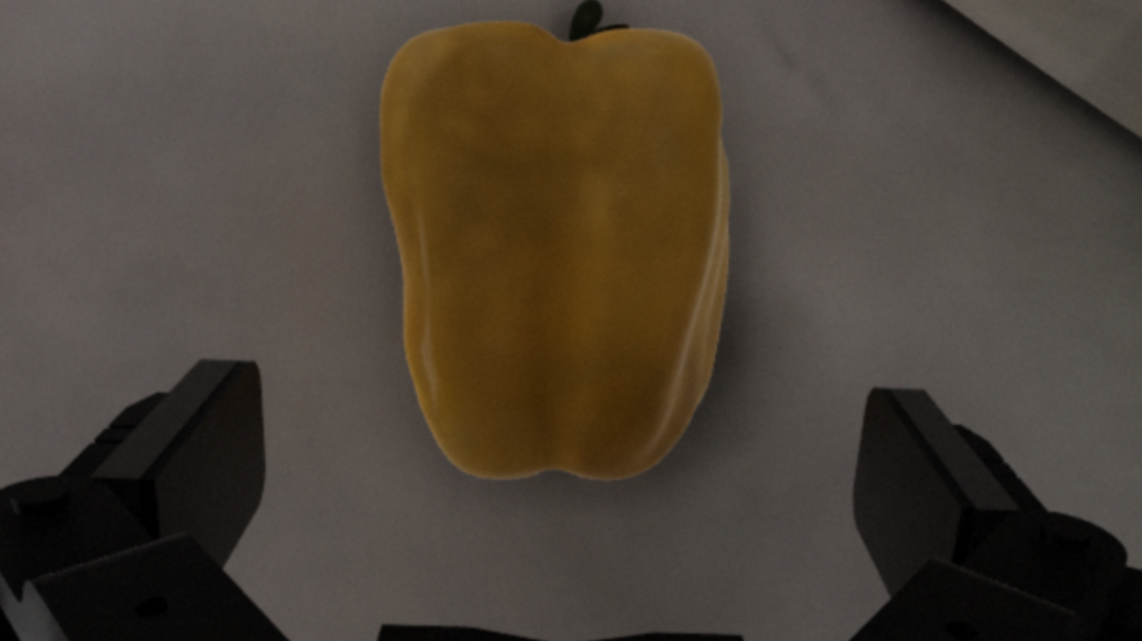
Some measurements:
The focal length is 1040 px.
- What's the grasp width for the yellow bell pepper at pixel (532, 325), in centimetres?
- About 6.2 centimetres
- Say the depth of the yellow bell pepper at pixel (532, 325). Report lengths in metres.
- About 0.188 metres
